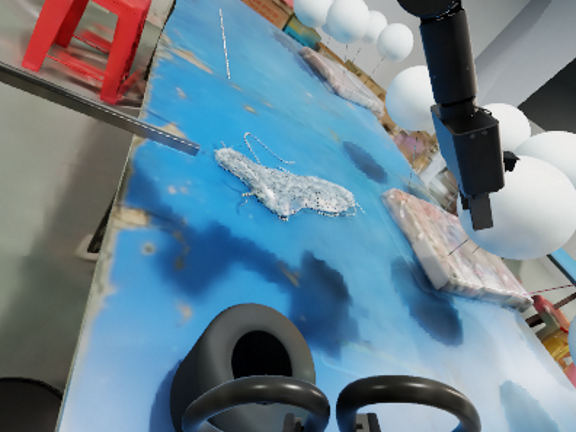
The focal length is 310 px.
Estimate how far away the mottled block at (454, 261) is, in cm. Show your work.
Physical size ≈ 48.0 cm
Edge pixels: (381, 193), (500, 303)
Apparent size = √((500 - 381)² + (303 - 193)²) = 162 px
Distance from the camera = focal length × physical size / apparent size = 310 × 48.0 / 162 = 91.9 cm
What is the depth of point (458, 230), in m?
1.081
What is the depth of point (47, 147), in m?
1.172
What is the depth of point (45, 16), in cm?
129.2
